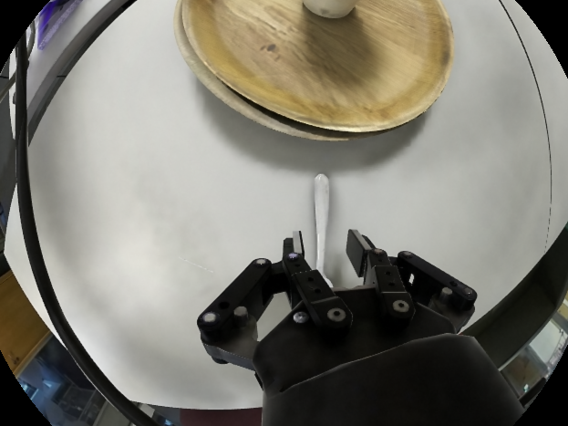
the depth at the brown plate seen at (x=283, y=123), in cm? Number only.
15.2

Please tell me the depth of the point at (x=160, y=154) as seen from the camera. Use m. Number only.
0.200

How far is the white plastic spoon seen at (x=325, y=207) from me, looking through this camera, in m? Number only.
0.205

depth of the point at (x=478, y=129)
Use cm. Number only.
18.1

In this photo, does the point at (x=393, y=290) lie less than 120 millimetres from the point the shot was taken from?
Yep

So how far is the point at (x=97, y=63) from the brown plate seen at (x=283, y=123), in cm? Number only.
27.8

